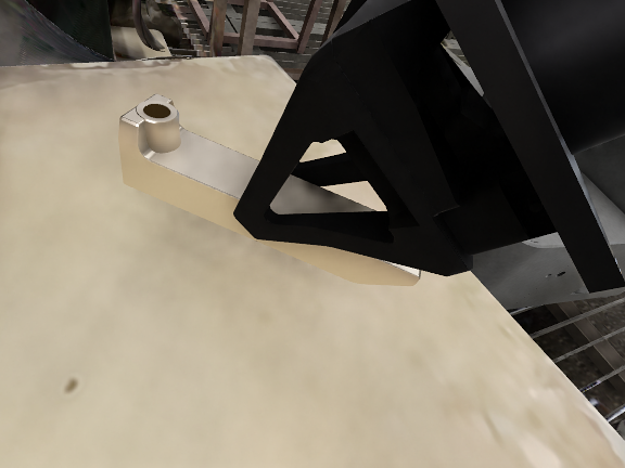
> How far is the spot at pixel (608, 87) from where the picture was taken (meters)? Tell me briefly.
0.071 m from the camera.
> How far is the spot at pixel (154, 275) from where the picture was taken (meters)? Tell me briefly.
0.166 m from the camera.
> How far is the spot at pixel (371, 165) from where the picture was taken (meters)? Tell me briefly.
0.097 m from the camera.
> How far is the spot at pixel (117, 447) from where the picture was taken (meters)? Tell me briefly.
0.122 m from the camera.
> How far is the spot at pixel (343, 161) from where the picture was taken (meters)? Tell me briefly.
0.148 m from the camera.
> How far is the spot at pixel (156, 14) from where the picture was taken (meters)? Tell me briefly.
0.948 m from the camera.
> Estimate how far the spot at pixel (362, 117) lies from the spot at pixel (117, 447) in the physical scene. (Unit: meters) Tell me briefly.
Estimated: 0.129 m.
